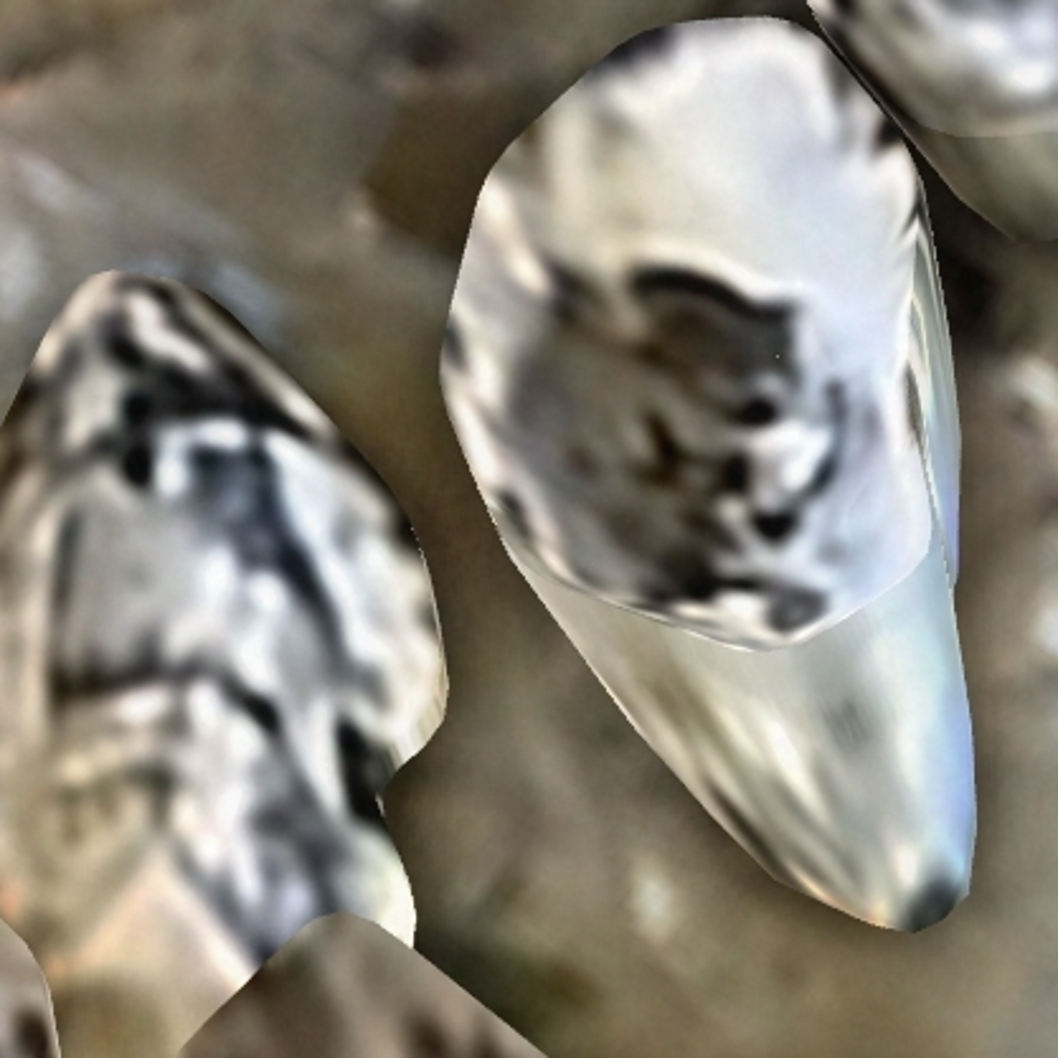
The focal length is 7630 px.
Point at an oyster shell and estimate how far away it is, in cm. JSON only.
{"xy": [602, 338], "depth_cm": 60.8}
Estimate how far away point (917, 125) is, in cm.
61.7
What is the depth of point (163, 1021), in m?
0.597
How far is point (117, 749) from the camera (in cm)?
60.5
